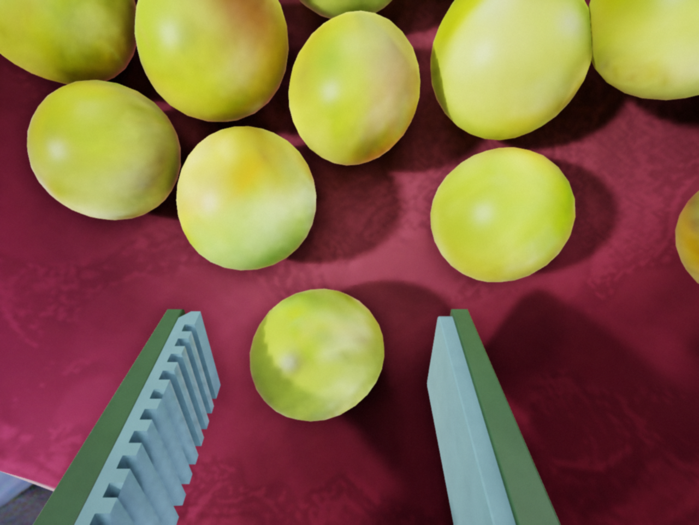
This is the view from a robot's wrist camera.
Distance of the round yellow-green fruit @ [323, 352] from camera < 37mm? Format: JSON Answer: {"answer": false}
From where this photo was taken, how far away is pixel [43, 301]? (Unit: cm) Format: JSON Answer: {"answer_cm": 10.4}
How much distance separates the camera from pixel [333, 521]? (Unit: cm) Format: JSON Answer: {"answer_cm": 11.0}
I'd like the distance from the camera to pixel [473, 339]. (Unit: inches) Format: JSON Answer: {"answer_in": 3.2}
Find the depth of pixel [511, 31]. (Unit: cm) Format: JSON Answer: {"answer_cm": 8.3}
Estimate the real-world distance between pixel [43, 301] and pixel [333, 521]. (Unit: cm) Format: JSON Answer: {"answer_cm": 9.5}
